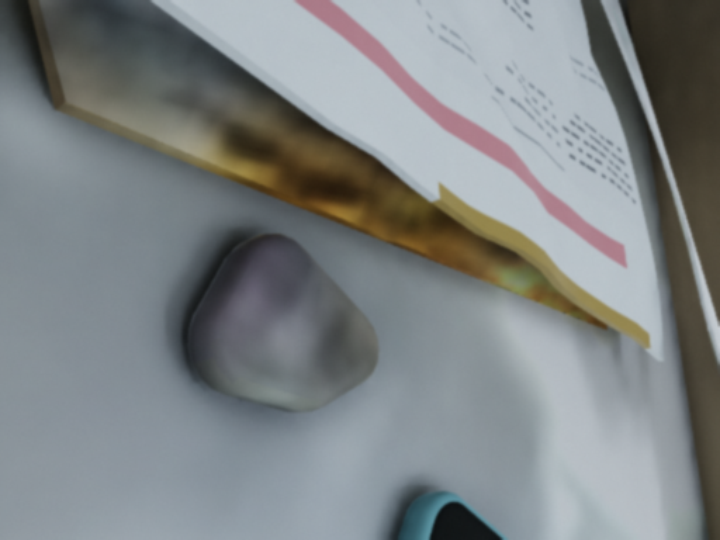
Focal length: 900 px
whether the point at (371, 232) is farther from the viewer than the point at (671, 177)
=> Nope.
What depth would a depth sensor at the camera report for the pebble at (263, 338)? Tell me briefly.
=> Looks like 182 mm.
The point at (619, 477) or the point at (279, 14), farther from camera? Answer in a sentence.
=> The point at (619, 477) is deeper.
distance from camera to the point at (270, 304)? Tell me briefly.
=> Roughly 185 mm.
is the point at (34, 539) closer than 400 mm to the camera
=> Yep.
How far does the camera sit from the point at (272, 363)? Tell me briefly.
=> Around 182 mm.
